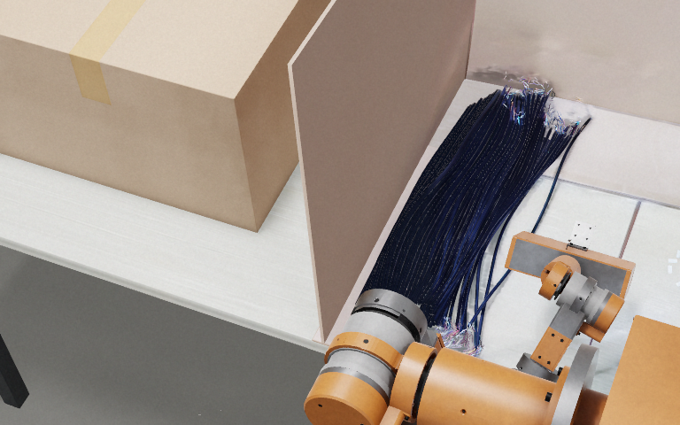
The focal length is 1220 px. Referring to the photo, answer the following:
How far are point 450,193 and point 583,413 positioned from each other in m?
0.82

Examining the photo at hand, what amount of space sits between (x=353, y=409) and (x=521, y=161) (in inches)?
35.22

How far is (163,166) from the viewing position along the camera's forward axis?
1.87 metres

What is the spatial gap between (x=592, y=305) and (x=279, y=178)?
660mm

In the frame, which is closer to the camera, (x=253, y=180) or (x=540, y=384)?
(x=540, y=384)

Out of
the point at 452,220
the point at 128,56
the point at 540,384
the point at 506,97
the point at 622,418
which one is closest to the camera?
the point at 622,418

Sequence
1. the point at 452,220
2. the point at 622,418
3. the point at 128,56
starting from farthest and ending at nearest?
the point at 452,220
the point at 128,56
the point at 622,418

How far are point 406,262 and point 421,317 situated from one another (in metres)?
0.63

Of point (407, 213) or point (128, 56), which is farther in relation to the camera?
point (407, 213)

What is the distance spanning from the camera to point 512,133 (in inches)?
76.00

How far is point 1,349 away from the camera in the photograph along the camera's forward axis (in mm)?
2452

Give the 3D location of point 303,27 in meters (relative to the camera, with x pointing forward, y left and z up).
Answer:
(1.846, 0.055, 0.278)

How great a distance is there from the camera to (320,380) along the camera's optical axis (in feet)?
3.72

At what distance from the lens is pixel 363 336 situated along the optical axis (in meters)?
1.15

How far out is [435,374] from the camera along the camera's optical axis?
44.09 inches

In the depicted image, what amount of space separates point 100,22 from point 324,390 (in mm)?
869

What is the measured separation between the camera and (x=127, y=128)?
1.84 metres

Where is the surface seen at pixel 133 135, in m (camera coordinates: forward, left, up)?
(1.843, 0.311, 0.117)

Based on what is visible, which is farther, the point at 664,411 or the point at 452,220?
the point at 452,220

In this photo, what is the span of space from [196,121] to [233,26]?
0.15m

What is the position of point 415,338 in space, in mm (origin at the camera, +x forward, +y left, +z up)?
(1196, -74, -123)

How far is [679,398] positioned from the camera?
1030mm

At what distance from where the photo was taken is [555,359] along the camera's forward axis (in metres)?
1.44
